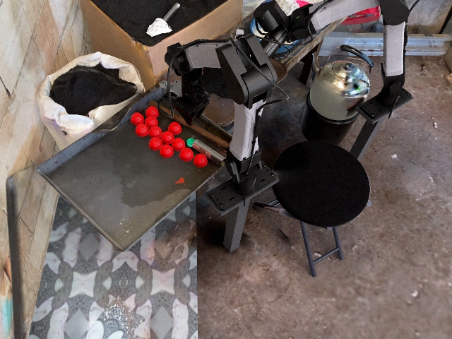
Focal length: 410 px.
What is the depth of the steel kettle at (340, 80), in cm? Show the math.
Actual size: about 29.0 cm
Edge pixels: (337, 120), (344, 44)
Apparent size = sqrt((344 - 337)^2 + (120 - 44)^2) = 76 px
Distance = focal length * actual size / apparent size = 410 * 29.0 / 76 = 156.4 cm
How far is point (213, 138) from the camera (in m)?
1.255
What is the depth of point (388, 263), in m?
1.523
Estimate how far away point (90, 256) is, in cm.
137.2
